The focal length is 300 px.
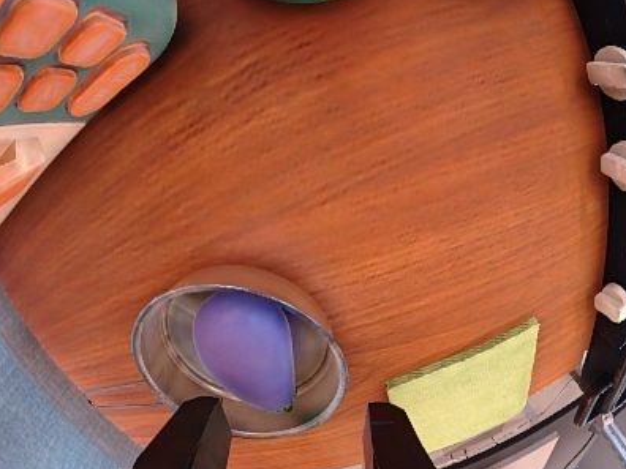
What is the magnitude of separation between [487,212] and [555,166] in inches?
1.88

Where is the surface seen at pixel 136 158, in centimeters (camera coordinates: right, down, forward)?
(-7.5, -3.3, 10.9)

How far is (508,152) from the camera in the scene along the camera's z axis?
11.0 centimetres

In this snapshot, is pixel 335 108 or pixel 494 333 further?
pixel 494 333

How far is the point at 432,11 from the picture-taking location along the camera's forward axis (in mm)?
90

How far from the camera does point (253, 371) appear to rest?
0.10 metres

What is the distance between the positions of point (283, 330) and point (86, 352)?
0.504ft

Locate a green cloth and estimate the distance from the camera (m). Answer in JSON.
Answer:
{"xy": [479, 386], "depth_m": 0.151}

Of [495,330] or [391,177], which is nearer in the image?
[391,177]

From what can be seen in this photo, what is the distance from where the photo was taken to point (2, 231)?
11.8 centimetres

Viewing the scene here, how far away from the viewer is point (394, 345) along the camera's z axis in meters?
0.14

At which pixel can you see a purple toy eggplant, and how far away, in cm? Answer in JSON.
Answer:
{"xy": [252, 370], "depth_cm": 9.8}

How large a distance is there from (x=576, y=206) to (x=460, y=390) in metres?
0.13

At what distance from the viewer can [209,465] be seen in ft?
0.22

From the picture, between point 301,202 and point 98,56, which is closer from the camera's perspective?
point 98,56

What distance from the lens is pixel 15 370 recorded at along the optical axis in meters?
0.16

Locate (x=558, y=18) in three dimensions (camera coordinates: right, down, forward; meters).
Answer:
(0.119, -0.110, 0.083)

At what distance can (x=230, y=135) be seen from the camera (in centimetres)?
10.8

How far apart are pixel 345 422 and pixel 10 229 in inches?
9.86
